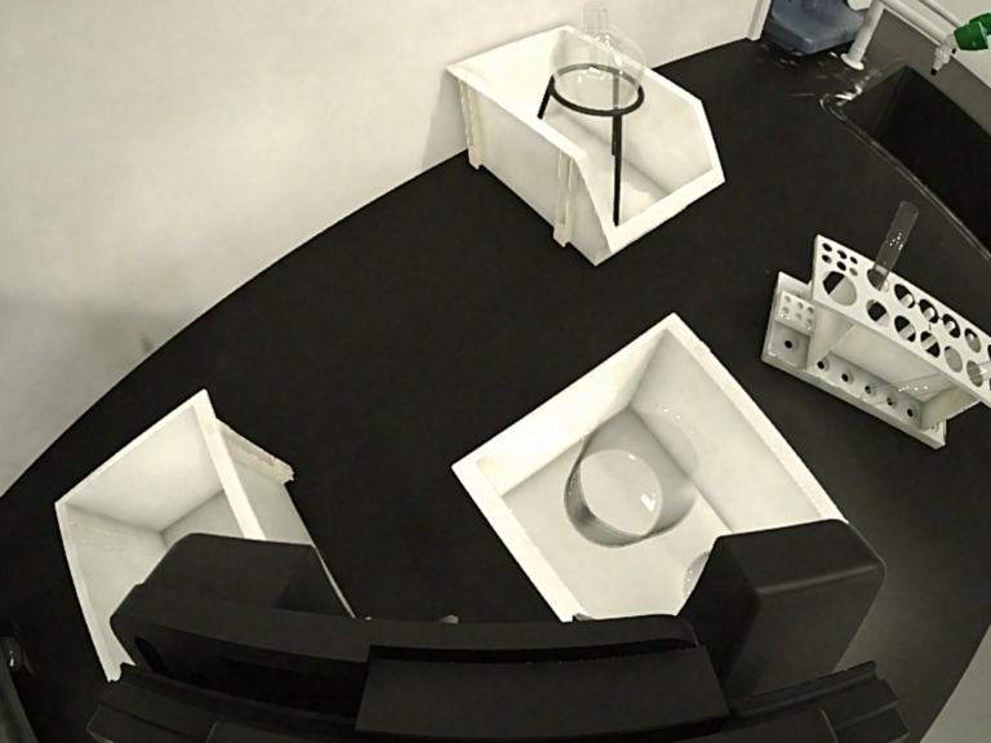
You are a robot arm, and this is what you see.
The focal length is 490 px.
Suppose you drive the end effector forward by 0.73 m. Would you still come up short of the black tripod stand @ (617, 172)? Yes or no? no
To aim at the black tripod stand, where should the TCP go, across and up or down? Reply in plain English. Shift it 0.088 m to the right and 0.155 m up.
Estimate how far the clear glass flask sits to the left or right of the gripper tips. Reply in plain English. Roughly 0.051 m to the right for the clear glass flask.
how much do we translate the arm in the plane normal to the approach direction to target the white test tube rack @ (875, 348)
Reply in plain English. Go 0.312 m to the right and 0.034 m up.
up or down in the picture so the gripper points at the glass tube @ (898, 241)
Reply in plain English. Needs to go up.
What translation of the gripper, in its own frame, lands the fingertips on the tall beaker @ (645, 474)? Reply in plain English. Using the gripper's own axes, the move from the fingertips to the tall beaker @ (645, 474) is 0.098 m to the right, 0.056 m down and 0.183 m forward.
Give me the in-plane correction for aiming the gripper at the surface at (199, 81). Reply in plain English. 0.217 m to the left and 0.231 m up to line up with the surface at (199, 81).
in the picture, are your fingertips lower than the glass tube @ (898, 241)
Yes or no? Yes.
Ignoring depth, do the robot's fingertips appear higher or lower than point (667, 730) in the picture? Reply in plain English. The robot's fingertips are higher in the picture.
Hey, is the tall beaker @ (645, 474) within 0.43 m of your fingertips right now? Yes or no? yes
